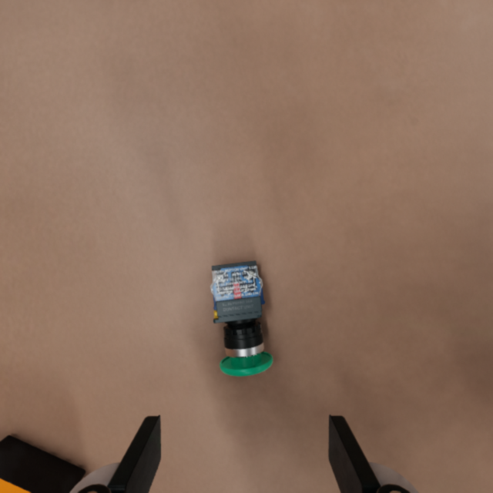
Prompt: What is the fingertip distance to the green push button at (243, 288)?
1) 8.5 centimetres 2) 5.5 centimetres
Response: 1

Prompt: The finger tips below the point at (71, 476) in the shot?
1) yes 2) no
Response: 2

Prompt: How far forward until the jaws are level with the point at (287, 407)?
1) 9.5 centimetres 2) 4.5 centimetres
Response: 1

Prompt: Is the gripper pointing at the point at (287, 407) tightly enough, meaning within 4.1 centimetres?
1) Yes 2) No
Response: 2

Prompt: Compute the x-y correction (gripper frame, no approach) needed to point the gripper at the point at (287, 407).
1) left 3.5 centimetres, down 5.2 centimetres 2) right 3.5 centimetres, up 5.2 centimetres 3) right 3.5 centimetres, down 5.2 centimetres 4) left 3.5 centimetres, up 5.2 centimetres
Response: 3

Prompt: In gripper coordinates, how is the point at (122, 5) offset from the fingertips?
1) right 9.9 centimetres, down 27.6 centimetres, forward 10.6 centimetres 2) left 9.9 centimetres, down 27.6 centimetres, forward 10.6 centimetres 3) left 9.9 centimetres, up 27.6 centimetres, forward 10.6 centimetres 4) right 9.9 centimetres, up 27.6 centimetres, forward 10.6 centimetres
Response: 3

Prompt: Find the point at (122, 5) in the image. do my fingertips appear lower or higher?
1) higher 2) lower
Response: 2

